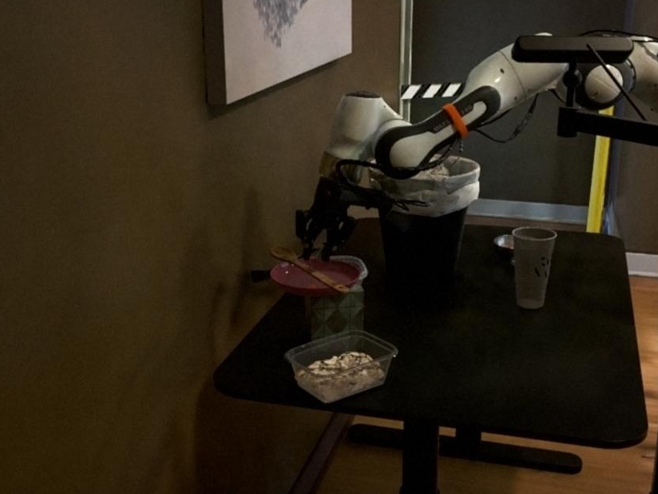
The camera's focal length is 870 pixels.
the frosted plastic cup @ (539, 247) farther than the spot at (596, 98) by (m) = 0.3
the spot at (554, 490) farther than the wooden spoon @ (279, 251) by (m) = 0.6
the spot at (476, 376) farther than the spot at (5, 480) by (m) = 0.6
